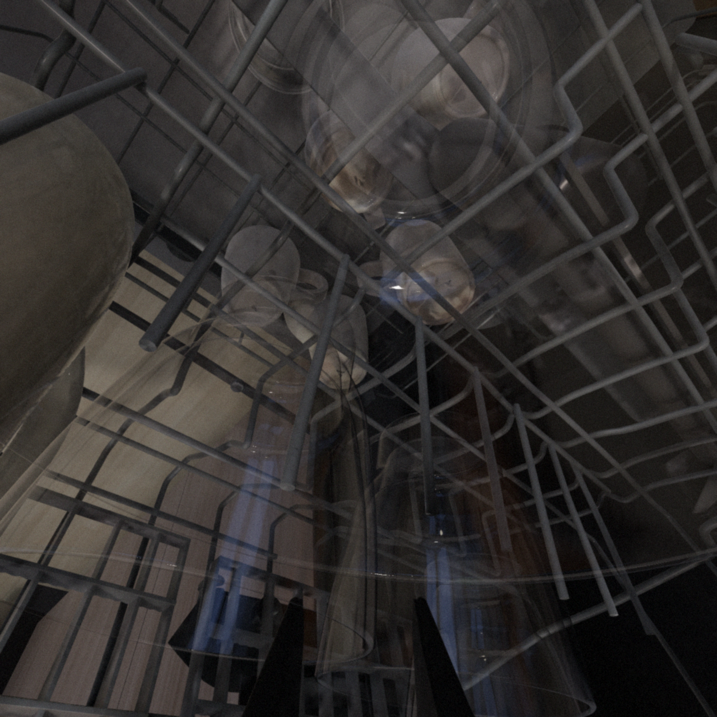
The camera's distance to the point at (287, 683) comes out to 81 mm.
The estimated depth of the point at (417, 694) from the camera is 94 mm.
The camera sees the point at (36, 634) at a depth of 1110 mm.
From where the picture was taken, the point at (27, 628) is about 1166 mm away.
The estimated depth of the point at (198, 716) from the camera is 410 mm.
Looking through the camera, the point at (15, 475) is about 115 mm away.
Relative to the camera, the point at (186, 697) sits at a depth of 160 mm.
